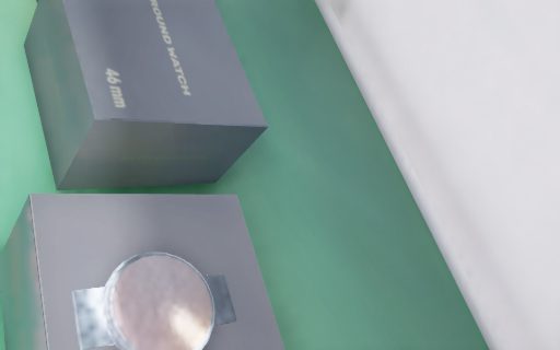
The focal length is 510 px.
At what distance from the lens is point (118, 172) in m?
0.257

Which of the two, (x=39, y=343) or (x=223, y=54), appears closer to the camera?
(x=39, y=343)

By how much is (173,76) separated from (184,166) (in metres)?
0.052

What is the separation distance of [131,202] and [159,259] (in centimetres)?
2.7

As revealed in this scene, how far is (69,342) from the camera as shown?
16.2 centimetres

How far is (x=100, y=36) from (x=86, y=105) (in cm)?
4.0

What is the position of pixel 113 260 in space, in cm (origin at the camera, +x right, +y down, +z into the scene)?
(-6.1, 3.1, 18.5)

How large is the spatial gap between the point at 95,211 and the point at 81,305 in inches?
1.47

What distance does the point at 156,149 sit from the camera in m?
0.251

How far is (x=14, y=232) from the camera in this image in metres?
0.196

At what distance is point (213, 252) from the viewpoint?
213mm

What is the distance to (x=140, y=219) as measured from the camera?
20.1cm

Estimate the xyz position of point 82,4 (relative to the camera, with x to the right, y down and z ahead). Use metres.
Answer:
(-0.094, -0.081, 0.241)

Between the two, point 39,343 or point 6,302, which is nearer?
point 39,343

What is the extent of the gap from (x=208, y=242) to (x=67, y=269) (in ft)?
0.192

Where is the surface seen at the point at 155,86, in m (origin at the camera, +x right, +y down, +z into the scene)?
(-0.059, -0.042, 0.240)

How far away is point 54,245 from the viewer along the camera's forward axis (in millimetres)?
176

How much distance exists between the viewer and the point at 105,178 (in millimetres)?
258

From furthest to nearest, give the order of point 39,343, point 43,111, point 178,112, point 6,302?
point 43,111
point 178,112
point 6,302
point 39,343

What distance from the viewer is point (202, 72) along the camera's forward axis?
26.5cm

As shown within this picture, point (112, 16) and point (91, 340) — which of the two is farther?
point (112, 16)

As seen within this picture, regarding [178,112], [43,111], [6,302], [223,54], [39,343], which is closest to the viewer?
[39,343]

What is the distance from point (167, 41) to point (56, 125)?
7.0cm
